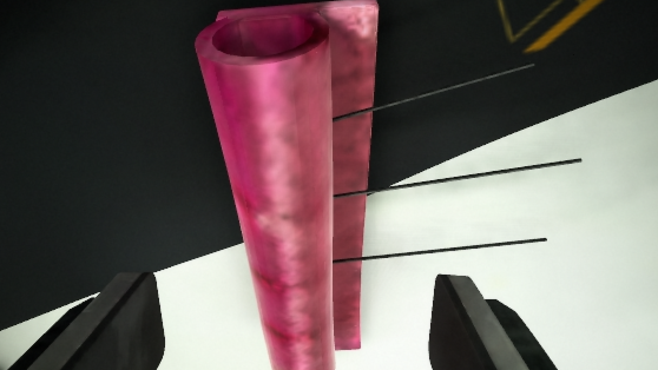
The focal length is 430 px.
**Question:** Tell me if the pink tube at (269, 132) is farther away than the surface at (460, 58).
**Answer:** No

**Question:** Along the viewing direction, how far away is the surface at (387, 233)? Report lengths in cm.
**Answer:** 16 centimeters

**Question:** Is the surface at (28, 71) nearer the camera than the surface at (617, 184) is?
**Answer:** Yes

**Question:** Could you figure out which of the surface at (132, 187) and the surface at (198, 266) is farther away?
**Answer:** The surface at (198, 266)

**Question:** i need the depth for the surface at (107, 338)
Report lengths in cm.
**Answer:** 7 centimeters

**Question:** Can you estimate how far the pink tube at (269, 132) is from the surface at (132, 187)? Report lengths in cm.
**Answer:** 7 centimeters

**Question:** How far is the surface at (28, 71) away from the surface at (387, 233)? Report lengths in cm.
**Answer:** 12 centimeters

